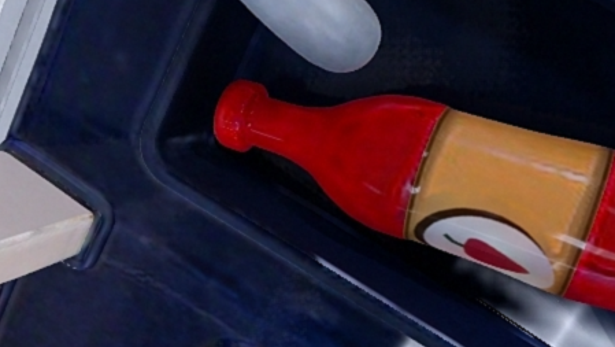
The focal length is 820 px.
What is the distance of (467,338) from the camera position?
7.27 inches

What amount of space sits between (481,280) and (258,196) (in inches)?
2.33

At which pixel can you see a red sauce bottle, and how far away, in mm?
(573, 214), 161 mm

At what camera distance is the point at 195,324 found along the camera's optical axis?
0.200 meters

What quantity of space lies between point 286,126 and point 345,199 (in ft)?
0.074

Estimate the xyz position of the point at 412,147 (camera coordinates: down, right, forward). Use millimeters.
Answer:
(-5, 22, 172)

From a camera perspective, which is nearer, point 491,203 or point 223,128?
point 491,203

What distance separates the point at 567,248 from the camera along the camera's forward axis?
0.532 ft

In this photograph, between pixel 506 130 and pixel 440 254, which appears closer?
pixel 506 130

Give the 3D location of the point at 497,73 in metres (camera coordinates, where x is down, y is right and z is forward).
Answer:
(-0.024, 0.045, 0.194)

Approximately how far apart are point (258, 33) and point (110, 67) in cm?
3.8

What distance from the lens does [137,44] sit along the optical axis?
0.641ft

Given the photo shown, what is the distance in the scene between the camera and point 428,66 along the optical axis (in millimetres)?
199

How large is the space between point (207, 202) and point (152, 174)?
0.015 m

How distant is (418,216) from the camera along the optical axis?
17.4 cm

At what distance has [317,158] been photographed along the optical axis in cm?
18.4

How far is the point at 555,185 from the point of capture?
163 mm

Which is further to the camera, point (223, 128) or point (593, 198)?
point (223, 128)
